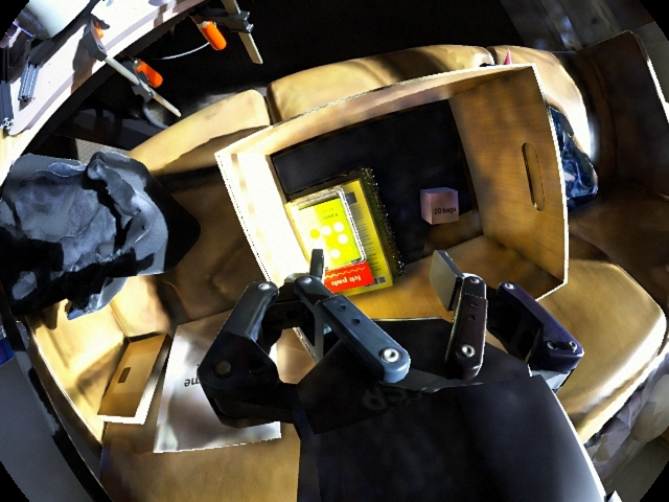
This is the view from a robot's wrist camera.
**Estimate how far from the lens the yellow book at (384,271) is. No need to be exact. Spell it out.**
forty-eight centimetres

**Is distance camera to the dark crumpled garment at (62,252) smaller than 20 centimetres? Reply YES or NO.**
NO

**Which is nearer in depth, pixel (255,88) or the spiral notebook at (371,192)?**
the spiral notebook at (371,192)

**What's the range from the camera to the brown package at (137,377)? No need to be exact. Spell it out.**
forty-three centimetres

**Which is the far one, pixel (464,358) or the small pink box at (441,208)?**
the small pink box at (441,208)

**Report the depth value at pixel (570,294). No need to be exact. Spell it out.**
thirty-four centimetres

